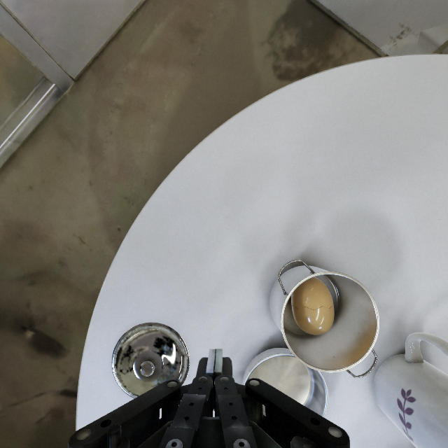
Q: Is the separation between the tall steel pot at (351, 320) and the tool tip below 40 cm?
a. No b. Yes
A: b
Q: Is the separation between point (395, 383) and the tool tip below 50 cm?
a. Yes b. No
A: a
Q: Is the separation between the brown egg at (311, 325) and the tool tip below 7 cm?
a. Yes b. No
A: b
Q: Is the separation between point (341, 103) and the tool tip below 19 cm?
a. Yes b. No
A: b
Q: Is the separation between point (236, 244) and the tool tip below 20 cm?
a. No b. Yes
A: b
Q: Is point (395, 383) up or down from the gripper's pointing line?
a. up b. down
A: b
